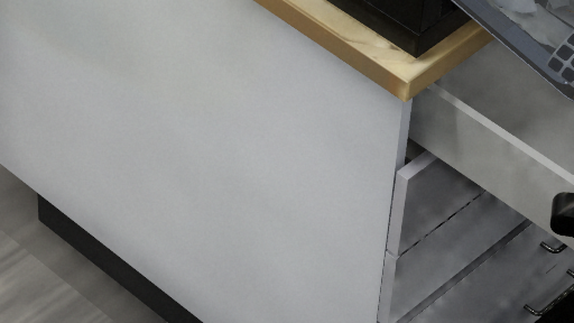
A straight line from the surface at <480, 262> to the counter drawer at <454, 246> would be 0.10 m long.
The distance between the lens and the counter drawer at <454, 246> is 2.85 m.
The surface at <155, 93> appears at a camera distance of 2.96 m.
The depth at the surface at <419, 123> is 2.63 m.
